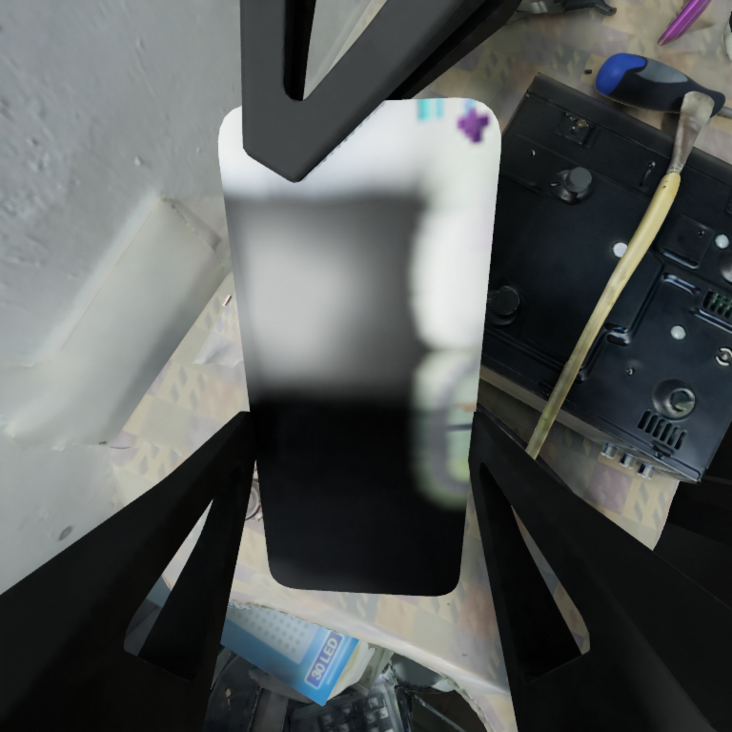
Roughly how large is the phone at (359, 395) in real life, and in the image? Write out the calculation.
True span: about 15.0 cm
Edge pixels: (359, 125), (359, 592)
Span in the image = 592 - 125 = 467 px
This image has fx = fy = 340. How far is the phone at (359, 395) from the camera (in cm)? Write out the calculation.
Depth = focal length * true span / span in the image = 340 * 15.0 / 467 = 10.9 cm
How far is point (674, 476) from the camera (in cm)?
21.7
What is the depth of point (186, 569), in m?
0.09
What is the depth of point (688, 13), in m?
0.26
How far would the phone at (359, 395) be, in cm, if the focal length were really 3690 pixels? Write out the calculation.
Depth = focal length * true span / span in the image = 3690 * 15.0 / 467 = 118.5 cm
